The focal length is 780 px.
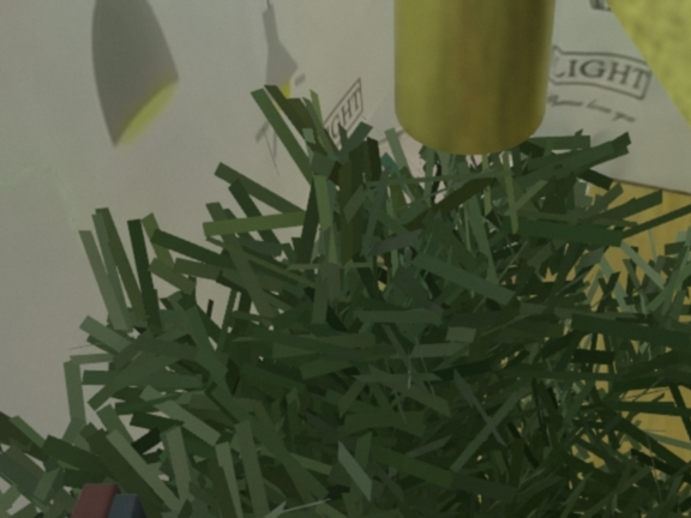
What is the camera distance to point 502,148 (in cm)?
8.9

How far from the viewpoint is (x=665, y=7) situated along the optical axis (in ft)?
0.208

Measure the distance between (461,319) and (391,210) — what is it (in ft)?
0.070

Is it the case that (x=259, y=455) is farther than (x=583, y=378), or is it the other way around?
(x=259, y=455)

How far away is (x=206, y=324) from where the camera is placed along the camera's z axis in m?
0.161

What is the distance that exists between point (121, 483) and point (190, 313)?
0.138 ft

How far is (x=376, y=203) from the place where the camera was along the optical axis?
4.47 inches

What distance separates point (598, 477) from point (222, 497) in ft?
0.343

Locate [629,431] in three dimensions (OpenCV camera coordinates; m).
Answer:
(0.063, 0.038, 0.171)

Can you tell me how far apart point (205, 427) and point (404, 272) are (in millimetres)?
62

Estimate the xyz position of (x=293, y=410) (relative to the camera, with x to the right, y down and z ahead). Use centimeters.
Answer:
(-1.0, 2.9, 15.1)

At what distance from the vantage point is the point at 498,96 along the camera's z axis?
84 mm

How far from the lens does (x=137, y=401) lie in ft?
0.492

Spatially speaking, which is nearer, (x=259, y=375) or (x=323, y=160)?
(x=323, y=160)

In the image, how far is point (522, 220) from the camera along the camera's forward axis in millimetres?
133

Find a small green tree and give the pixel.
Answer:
(230,443)

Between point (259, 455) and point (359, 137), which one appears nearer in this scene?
point (359, 137)

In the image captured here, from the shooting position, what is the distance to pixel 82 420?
147 mm
